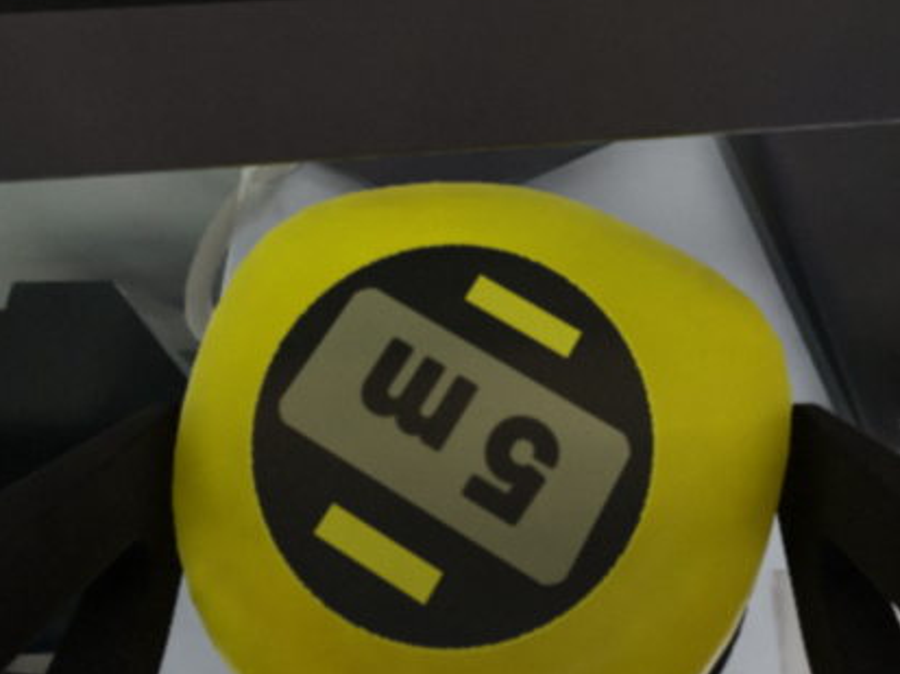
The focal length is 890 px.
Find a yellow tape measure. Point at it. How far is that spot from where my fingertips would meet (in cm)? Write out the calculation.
Where the fingertips would meet: at (486, 446), depth ≈ 10.3 cm
Yellow tape measure: at (441, 531), depth ≈ 8.6 cm
Ahead = object depth − fingertip depth = 8.6 − 10.3 = -1.7 cm
Right of the fingertips ≈ -0.4 cm
Down from the fingertips ≈ 0.4 cm
Distance = √(ahead² + right² + down²) = √((-1.7)² + (-0.4)² + 0.4²) = 1.8 cm
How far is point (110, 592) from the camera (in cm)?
8.9
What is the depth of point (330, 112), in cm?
7.8
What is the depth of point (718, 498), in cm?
8.9
